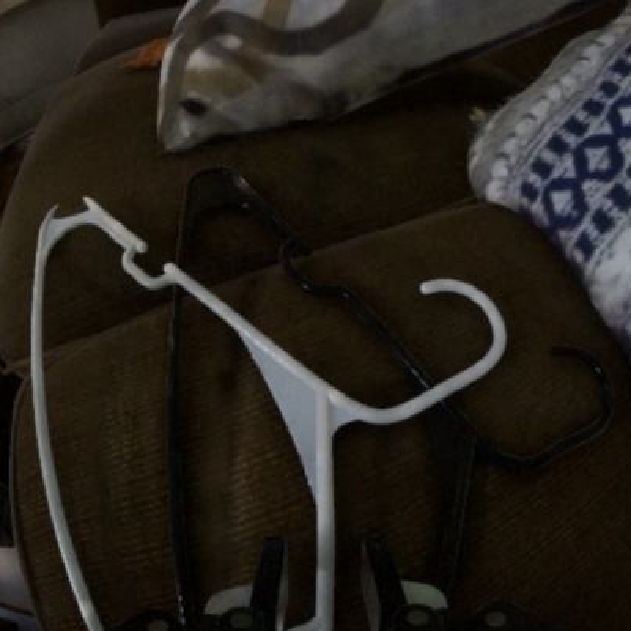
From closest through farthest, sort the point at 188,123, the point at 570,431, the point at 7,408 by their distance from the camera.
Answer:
the point at 570,431 → the point at 188,123 → the point at 7,408

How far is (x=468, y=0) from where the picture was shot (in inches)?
6.66

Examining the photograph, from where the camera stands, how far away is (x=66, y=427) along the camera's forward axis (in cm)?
15.5

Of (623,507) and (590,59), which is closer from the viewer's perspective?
(623,507)

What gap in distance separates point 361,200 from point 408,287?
0.319 feet

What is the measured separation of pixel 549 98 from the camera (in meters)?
0.20

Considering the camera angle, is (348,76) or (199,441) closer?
(199,441)

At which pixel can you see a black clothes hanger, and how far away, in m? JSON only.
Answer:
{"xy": [450, 453], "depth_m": 0.145}

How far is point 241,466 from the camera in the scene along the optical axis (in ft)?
0.48

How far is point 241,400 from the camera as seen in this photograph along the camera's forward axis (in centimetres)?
16.5

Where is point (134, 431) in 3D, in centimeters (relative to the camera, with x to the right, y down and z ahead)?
(-8.6, 5.6, 15.4)

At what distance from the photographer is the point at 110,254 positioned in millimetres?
211

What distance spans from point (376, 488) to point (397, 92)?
1.171 ft

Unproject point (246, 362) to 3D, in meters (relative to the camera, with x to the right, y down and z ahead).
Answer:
(-0.034, 0.023, 0.176)

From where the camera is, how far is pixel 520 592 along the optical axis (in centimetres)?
11.1

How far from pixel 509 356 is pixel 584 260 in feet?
0.29

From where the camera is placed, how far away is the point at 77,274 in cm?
20.4

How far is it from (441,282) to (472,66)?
34.7 centimetres

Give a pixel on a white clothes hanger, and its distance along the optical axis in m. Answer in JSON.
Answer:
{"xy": [328, 413], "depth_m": 0.150}
